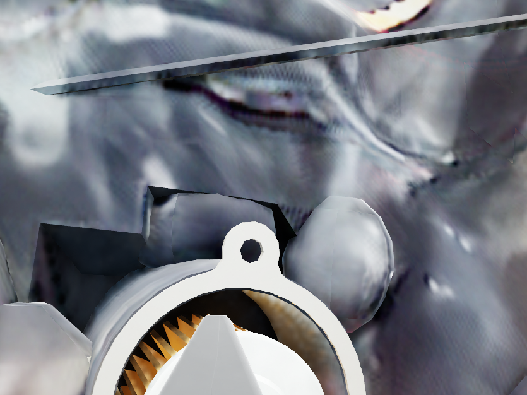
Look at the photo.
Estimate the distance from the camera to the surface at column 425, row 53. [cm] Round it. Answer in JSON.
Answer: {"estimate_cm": 21}
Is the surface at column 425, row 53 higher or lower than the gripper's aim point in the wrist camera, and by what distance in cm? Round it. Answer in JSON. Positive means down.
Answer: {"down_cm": -2}
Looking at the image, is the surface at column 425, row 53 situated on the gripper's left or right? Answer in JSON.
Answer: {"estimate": "right"}
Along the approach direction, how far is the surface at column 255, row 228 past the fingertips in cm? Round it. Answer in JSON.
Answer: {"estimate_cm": 3}
